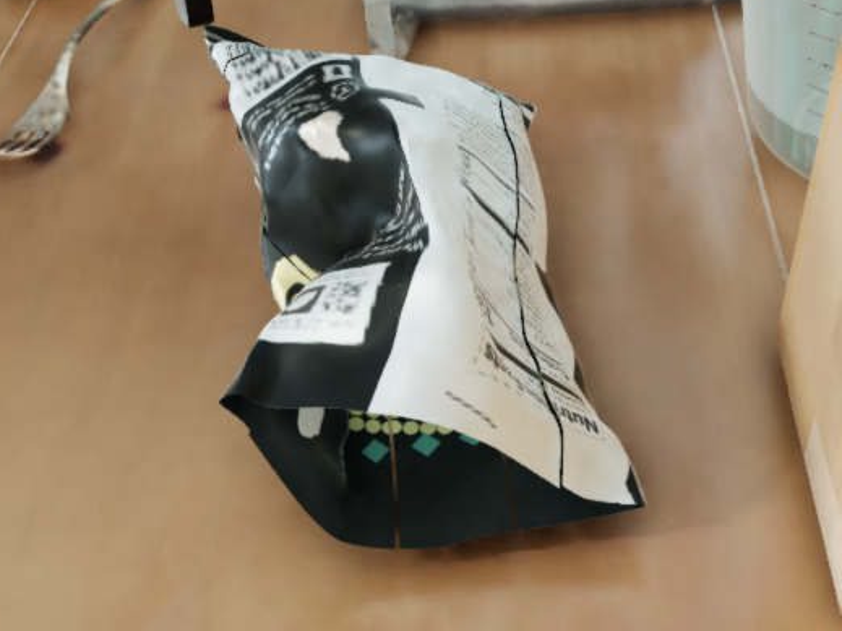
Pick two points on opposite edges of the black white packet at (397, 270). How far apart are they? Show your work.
True size ≈ 13.9 cm
Opposite edges: (357, 55), (450, 544)
Size in the image = √((450 - 357)² + (544 - 55)²) = 498 px
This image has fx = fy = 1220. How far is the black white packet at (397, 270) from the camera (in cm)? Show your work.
Depth = focal length × true size / size in the image = 1220 × 13.9 / 498 = 34.1 cm
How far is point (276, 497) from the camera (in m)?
0.333
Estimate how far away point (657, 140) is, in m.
0.429
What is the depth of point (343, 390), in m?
0.279
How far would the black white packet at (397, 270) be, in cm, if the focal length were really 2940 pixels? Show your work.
Depth = focal length × true size / size in the image = 2940 × 13.9 / 498 = 82.1 cm
